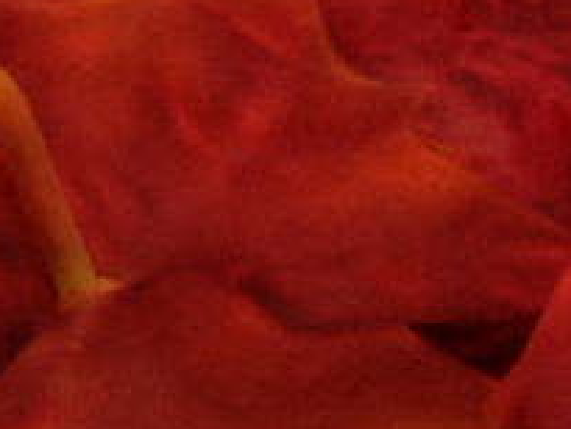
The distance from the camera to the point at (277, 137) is 38cm.
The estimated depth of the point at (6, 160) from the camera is 35cm.
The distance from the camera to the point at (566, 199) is 44cm.
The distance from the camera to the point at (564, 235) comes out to 37cm.
